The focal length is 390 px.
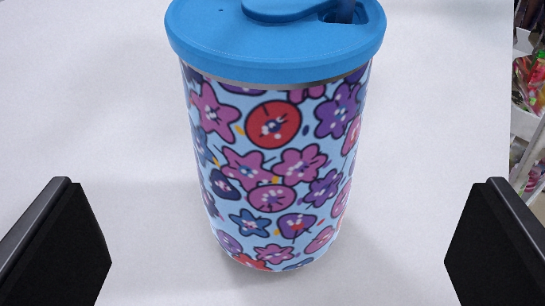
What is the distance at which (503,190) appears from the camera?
8.3 cm

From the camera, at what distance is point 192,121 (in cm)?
15.4

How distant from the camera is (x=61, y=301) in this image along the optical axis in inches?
3.19

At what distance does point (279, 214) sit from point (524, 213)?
98mm

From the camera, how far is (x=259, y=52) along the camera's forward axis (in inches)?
4.73

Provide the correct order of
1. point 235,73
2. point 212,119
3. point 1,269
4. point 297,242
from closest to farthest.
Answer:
point 1,269 → point 235,73 → point 212,119 → point 297,242

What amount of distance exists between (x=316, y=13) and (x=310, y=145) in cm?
4.7

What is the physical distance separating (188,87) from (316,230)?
0.278ft

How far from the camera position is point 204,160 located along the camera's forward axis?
0.161m

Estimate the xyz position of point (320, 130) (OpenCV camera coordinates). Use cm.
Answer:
(1.7, -0.8, 13.7)

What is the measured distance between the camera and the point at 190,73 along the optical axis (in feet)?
0.440

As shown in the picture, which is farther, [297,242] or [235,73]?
[297,242]

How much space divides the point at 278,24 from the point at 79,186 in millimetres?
83

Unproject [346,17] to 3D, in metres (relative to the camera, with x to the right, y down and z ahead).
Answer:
(0.026, -0.047, 0.136)

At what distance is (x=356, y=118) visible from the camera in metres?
0.148

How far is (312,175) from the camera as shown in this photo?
0.150 meters

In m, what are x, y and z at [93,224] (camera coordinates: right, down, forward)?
(-0.043, 0.017, 0.095)

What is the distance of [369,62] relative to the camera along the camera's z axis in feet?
0.450

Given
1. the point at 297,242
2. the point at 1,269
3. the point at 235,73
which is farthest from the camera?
the point at 297,242

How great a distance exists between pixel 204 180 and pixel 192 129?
0.026 metres

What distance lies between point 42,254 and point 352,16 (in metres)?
0.116

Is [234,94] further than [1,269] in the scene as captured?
Yes

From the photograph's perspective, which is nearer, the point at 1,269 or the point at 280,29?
the point at 1,269
